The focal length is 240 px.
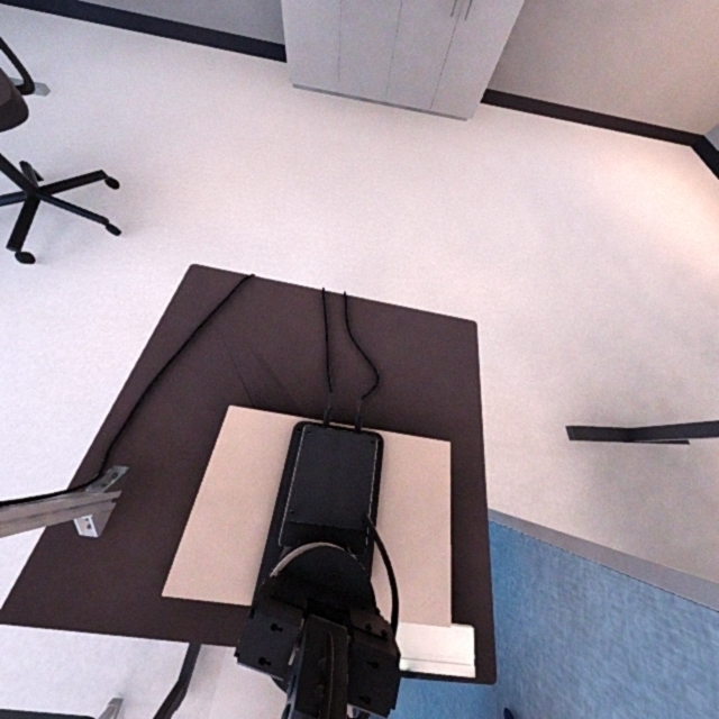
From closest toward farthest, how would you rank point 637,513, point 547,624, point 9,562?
point 547,624 < point 9,562 < point 637,513

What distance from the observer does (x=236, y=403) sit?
34.0cm

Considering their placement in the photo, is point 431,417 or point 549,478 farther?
point 549,478

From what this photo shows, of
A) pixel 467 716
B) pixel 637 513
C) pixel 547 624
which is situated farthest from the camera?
pixel 637 513

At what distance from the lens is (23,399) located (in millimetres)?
916

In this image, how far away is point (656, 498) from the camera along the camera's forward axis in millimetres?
1105

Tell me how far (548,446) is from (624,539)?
0.443 meters

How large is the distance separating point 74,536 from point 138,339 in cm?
107.3

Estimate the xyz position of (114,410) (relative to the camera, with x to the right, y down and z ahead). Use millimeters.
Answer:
(-327, 68, 317)

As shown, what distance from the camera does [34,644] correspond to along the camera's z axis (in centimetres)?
69.5

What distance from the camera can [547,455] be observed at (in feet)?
3.645

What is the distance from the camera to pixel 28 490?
82.0 centimetres

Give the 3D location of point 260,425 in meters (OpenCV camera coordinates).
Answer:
(-0.136, 0.090, 0.324)

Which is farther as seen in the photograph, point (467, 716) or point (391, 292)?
point (391, 292)

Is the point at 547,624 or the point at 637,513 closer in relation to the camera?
the point at 547,624

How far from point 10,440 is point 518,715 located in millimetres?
1609

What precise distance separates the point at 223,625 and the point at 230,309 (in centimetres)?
39.9

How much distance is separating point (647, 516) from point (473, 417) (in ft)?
4.743

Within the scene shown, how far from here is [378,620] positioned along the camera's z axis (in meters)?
0.181

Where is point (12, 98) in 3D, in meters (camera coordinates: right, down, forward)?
(-1.231, -0.928, 0.844)

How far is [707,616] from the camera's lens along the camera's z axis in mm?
240

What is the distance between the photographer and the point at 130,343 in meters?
1.048

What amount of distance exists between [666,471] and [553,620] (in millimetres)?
1453
